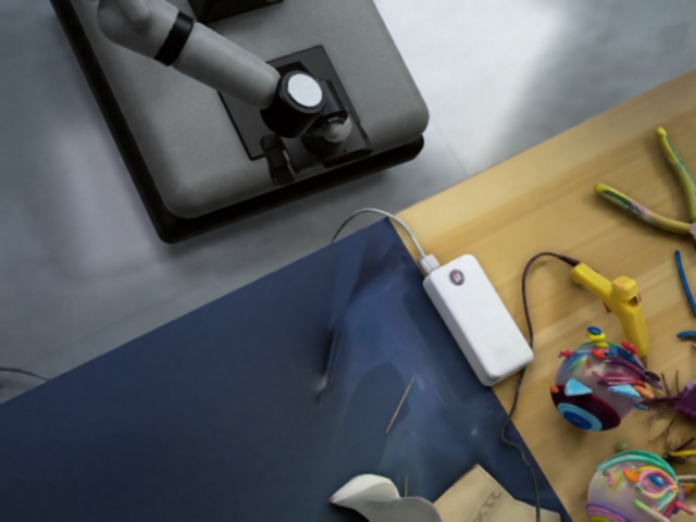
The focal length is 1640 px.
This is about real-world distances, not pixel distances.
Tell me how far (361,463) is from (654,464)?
13.03 inches

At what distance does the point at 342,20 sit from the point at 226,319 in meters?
0.939

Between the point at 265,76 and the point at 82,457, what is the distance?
1.598 ft

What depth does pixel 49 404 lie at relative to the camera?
1.795 m

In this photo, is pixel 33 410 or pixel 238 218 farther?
pixel 238 218

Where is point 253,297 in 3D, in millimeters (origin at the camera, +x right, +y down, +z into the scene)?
(-109, 42, 1905)

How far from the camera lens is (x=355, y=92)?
8.699 ft

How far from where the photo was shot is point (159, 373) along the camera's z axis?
1.841 meters

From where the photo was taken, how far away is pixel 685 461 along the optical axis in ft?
6.445

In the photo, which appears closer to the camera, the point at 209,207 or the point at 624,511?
the point at 624,511

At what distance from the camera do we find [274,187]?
260.3 centimetres

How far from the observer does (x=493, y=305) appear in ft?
6.416

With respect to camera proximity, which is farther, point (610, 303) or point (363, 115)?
point (363, 115)

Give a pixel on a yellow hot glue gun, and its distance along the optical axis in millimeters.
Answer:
[621,296], 1944 millimeters

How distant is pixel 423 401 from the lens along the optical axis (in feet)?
6.286

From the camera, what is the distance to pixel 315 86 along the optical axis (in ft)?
6.354

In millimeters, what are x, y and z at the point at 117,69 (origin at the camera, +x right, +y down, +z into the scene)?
(-359, -300, 2568)

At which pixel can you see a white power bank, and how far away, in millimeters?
[460, 299], 1944 millimeters

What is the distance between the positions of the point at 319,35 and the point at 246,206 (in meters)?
0.305
